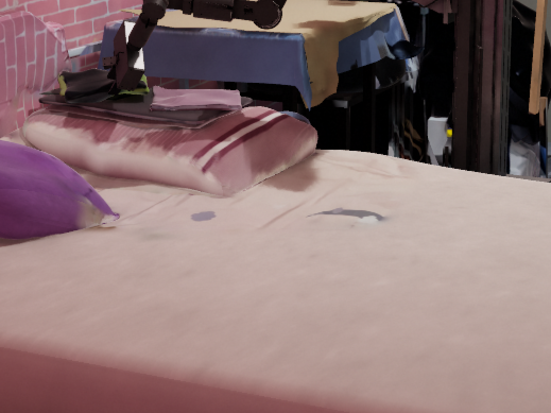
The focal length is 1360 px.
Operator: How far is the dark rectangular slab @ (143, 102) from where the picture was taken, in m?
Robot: 3.52
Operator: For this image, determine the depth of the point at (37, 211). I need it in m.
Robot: 2.93
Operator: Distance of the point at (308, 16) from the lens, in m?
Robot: 3.91
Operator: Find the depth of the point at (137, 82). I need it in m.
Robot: 3.37
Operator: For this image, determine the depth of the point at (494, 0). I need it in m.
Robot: 3.52
